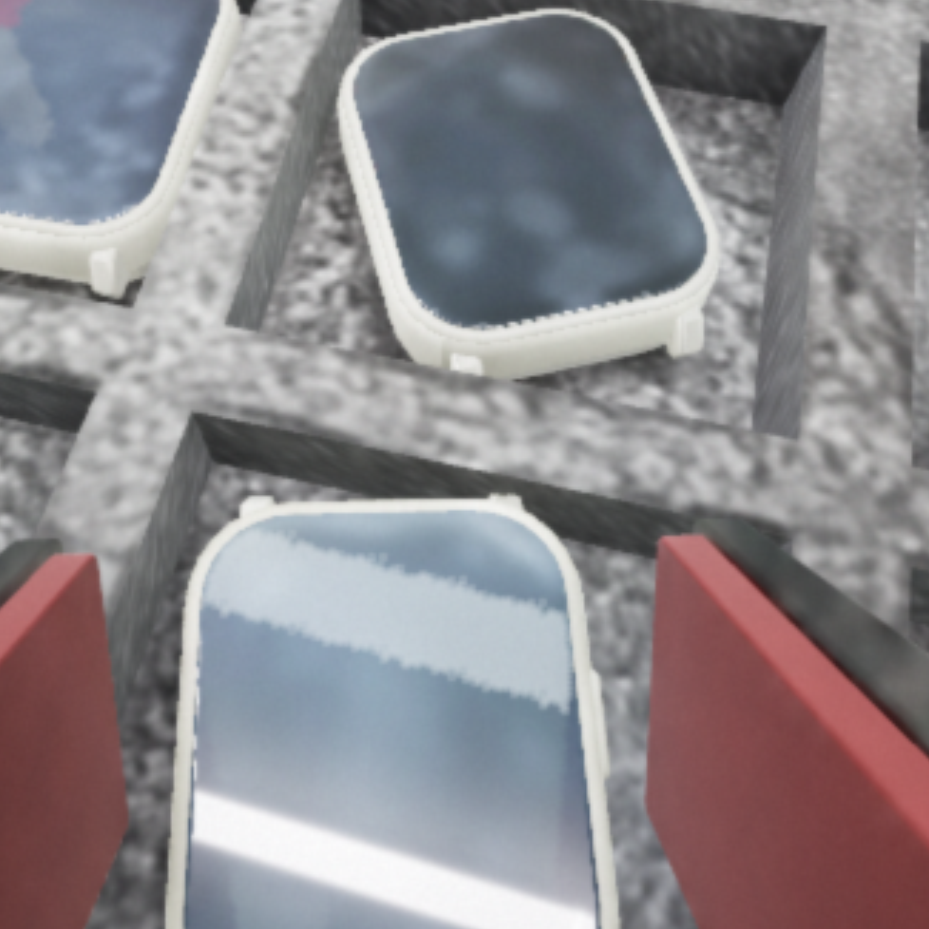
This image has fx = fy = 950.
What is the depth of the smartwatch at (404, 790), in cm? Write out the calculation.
Physical size ≈ 3.7 cm
Edges: (174, 793), (603, 788)
Size in the image = √((603 − 174)² + (793 − 788)²) = 429 px
Depth = focal length × physical size / size in the image = 950 × 3.7 / 429 = 8.2 cm
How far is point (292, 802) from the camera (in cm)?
8.2
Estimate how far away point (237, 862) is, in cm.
8.0
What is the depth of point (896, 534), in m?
0.090
